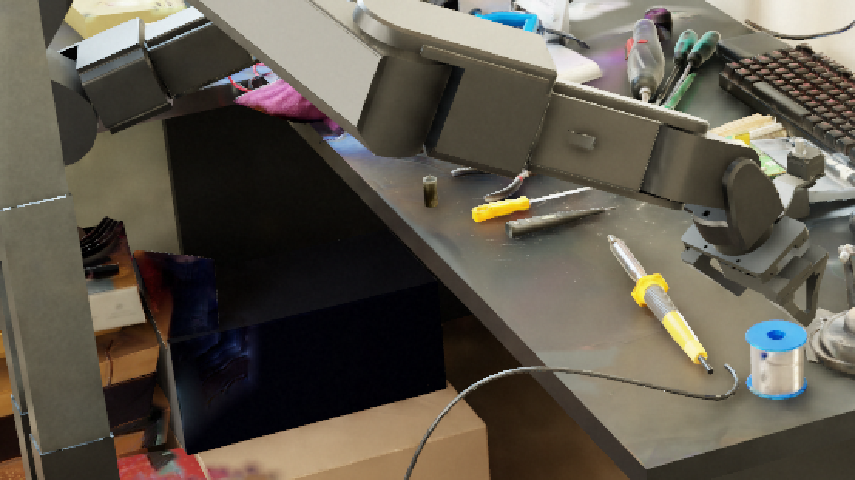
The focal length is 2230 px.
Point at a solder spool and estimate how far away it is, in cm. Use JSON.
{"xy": [770, 374], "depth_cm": 205.5}
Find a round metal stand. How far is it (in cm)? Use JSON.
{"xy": [829, 340], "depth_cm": 210.8}
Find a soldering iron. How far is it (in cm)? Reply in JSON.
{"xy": [673, 320], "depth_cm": 216.8}
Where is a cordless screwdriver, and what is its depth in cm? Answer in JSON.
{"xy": [645, 40], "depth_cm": 275.3}
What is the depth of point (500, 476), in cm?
337.8
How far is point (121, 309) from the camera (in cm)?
300.7
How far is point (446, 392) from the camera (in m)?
3.228
